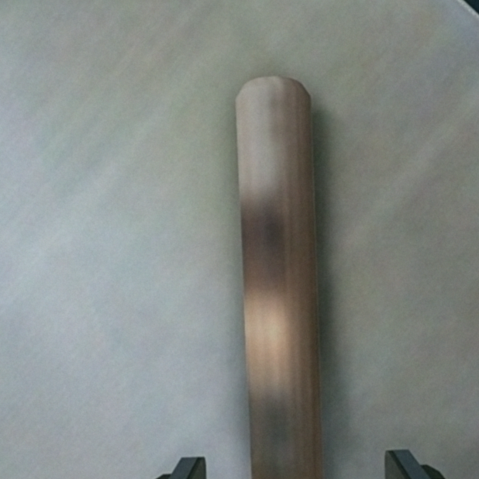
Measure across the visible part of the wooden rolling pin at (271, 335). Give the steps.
Actual span ~ 2.6 cm
Edges: (245, 337), (319, 334)
Apparent span = sqrt((319 - 245)**2 + (337 - 334)**2) = 74 px
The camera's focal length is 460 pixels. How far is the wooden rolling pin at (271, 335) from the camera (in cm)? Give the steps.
Distance from the camera = focal length * actual span / apparent span = 460 * 2.6 / 74 = 16.2 cm
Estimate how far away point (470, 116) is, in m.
0.181
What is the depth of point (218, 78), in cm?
17.8
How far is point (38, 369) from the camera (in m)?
0.181
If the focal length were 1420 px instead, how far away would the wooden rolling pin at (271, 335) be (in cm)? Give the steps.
Distance from the camera = focal length * actual span / apparent span = 1420 * 2.6 / 74 = 49.9 cm
